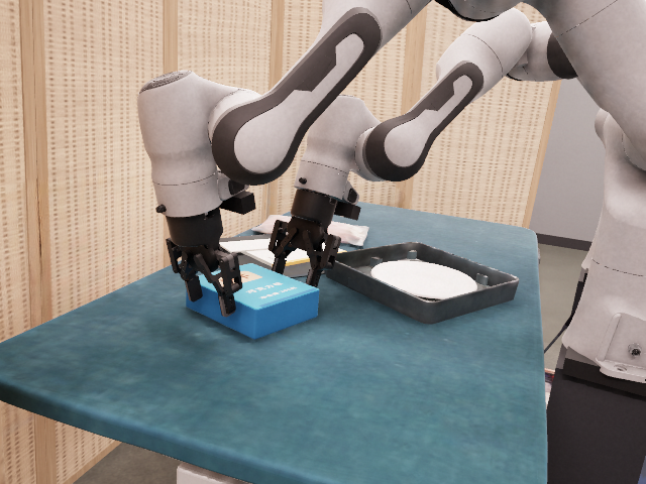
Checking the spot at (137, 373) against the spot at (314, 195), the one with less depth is the spot at (137, 373).
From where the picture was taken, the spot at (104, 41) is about 52.8 inches away.
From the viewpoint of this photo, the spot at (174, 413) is 25.5 inches away.
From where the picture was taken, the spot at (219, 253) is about 31.3 inches away.
